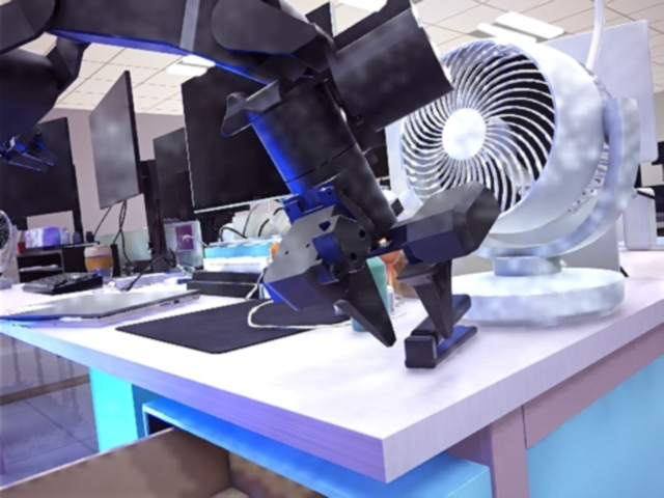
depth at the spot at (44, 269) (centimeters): 195
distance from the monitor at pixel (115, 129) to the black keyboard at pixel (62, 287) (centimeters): 49
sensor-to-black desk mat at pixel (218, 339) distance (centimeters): 60
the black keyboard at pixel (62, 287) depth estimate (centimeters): 146
